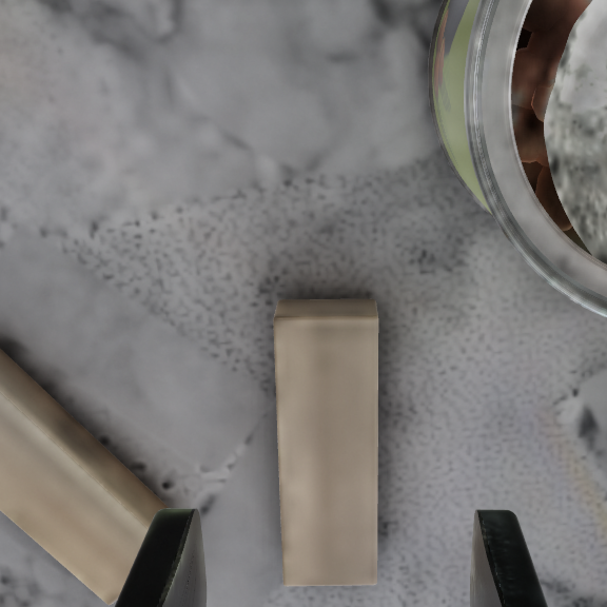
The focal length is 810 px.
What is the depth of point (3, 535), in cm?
22.6
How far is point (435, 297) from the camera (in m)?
0.207
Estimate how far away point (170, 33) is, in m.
0.186
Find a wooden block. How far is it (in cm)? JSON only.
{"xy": [345, 348], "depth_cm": 19.4}
